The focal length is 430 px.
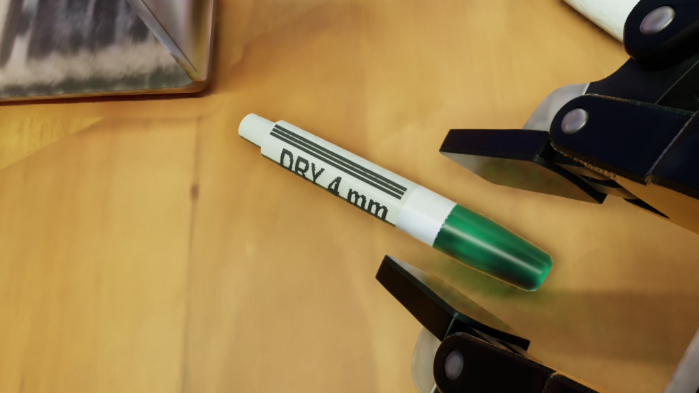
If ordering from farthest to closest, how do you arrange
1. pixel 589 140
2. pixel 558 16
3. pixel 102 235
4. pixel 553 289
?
pixel 102 235, pixel 558 16, pixel 553 289, pixel 589 140

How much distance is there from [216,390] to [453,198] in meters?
0.114

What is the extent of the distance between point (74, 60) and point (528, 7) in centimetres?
20.4

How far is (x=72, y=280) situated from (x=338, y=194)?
0.127 m

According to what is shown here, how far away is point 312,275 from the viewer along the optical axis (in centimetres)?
16.2

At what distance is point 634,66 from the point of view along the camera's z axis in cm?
7.5

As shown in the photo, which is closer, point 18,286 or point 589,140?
point 589,140

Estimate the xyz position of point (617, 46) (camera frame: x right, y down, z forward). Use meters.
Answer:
(0.099, -0.056, 0.157)

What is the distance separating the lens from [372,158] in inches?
6.62

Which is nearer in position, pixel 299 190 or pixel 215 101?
pixel 299 190

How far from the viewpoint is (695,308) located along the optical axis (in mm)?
132

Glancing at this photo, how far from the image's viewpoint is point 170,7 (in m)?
0.147

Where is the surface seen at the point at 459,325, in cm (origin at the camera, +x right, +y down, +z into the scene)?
(2.2, 2.5, 8.3)

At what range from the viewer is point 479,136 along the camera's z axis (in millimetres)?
102

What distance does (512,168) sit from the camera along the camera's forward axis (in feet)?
0.315

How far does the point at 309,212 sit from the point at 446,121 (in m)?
0.064

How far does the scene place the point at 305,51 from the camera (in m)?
0.188
